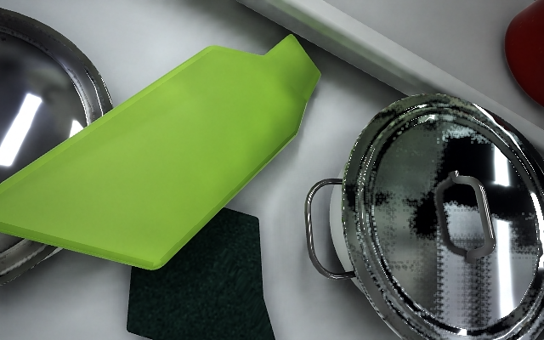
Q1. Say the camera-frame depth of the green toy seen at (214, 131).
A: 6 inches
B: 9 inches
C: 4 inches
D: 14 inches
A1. C

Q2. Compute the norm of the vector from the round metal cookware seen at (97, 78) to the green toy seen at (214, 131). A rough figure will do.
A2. 2 inches

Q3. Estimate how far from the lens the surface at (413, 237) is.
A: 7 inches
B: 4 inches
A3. B

